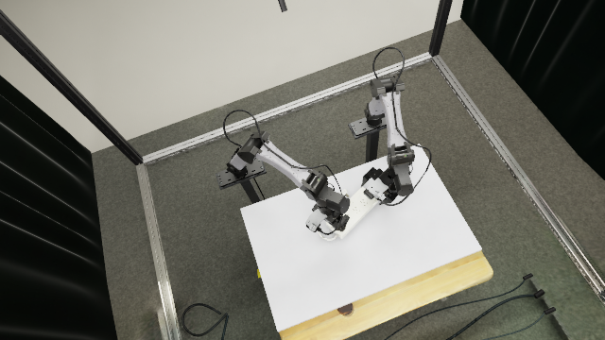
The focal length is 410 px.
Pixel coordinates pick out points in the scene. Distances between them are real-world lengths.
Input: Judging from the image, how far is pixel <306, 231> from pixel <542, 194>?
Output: Around 1.40 m.
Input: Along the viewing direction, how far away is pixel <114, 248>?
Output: It's roughly 2.32 m from the lens.
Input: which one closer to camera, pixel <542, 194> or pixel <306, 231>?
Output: Pixel <306, 231> is closer.
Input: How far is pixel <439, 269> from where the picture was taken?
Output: I'd say 1.50 m.
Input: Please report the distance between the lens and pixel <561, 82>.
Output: Estimated at 2.14 m.
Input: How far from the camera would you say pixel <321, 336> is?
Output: About 1.44 m from the camera.
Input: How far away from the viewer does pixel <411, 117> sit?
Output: It's 2.49 m away.
